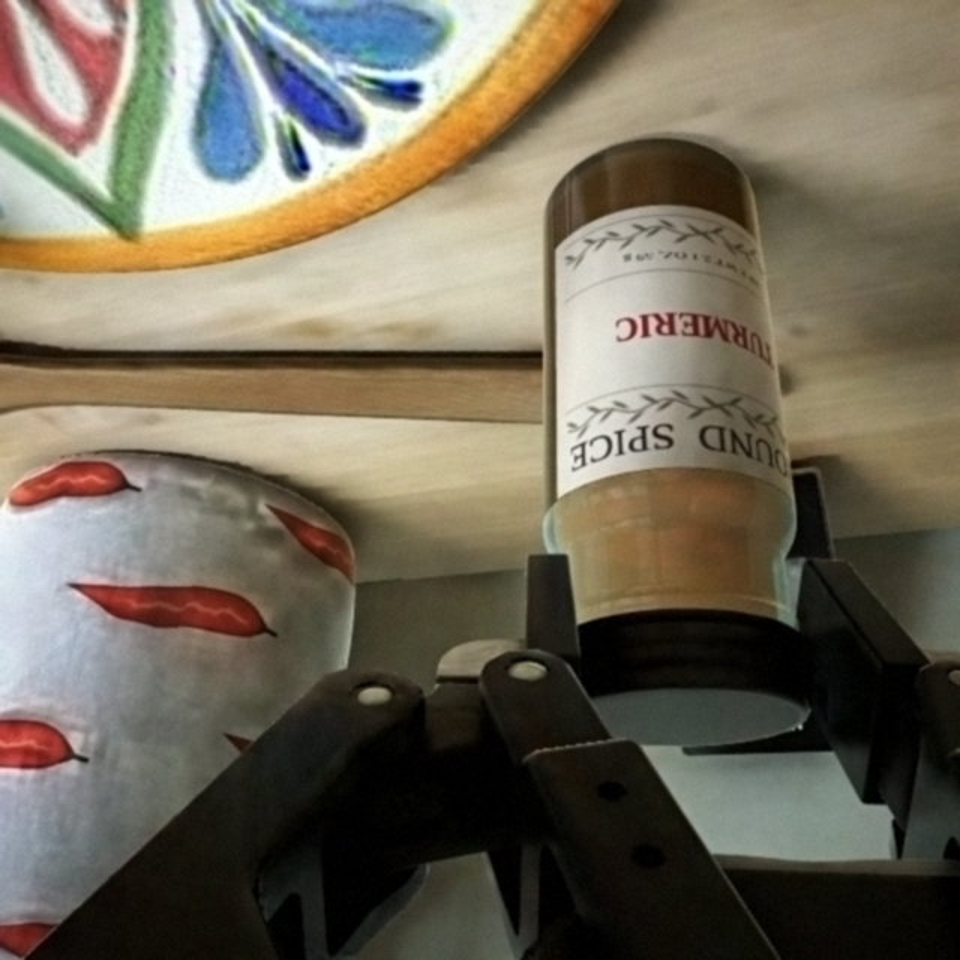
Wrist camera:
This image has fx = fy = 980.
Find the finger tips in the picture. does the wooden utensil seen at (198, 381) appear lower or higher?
higher
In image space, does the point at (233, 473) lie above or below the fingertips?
above
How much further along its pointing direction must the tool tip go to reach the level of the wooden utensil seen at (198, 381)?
4.4 in
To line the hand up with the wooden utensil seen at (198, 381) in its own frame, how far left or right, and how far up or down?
4.6 in to the left and 0.5 in up
